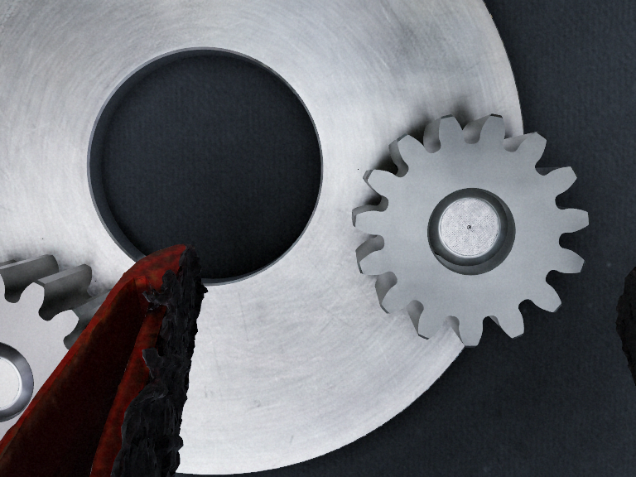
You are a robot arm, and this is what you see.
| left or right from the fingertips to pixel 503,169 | right |
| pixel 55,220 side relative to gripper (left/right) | left |
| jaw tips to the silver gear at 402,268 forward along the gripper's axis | 2 centimetres |
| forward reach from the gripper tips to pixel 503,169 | 3 centimetres |
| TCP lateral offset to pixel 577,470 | right 4 centimetres |
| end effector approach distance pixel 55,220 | 5 centimetres |
